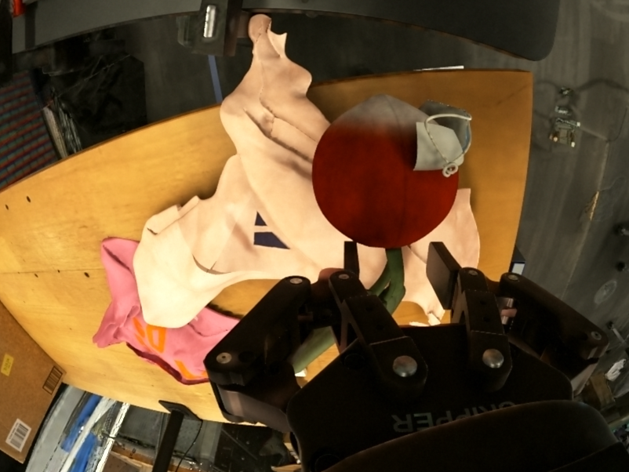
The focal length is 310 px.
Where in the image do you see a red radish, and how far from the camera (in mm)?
(393,170), 120 mm

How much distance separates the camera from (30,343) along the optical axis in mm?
519

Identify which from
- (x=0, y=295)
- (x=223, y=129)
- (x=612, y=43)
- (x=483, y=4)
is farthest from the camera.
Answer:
(x=612, y=43)

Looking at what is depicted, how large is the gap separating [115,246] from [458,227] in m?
0.336

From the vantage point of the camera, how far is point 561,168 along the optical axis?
1.043 metres

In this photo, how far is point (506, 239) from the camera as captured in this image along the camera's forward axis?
255 millimetres

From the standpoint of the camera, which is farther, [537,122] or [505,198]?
[537,122]

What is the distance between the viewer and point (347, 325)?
3.95 inches

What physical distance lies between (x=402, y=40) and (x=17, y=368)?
1484 millimetres

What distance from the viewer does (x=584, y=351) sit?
69 mm

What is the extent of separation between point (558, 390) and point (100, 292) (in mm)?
474

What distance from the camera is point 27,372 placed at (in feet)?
1.562

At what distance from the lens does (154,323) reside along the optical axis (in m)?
0.280

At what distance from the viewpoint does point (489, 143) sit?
0.676 ft

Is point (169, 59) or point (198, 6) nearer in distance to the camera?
point (198, 6)

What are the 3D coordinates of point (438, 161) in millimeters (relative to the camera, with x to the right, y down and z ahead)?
(49, -30, 113)

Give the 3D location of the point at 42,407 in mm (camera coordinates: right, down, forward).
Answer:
(-706, 452, 487)

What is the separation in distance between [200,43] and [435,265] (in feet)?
0.549
